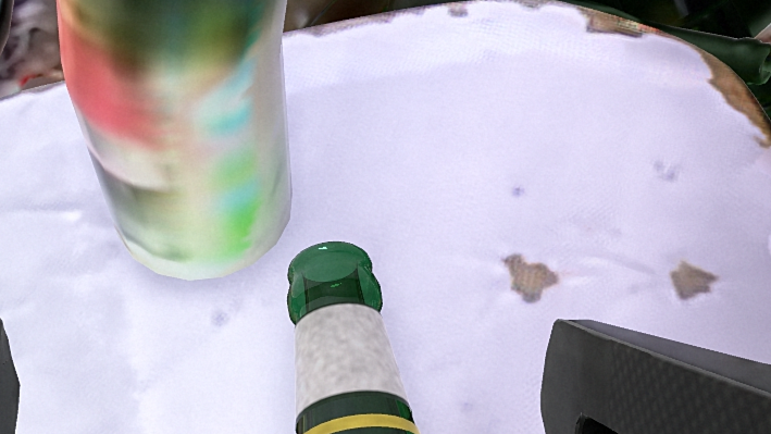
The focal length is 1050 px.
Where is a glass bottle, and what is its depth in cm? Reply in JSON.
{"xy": [204, 165], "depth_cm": 30.7}
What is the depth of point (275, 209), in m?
0.35
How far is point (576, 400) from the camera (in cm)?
12.0
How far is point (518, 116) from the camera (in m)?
0.39
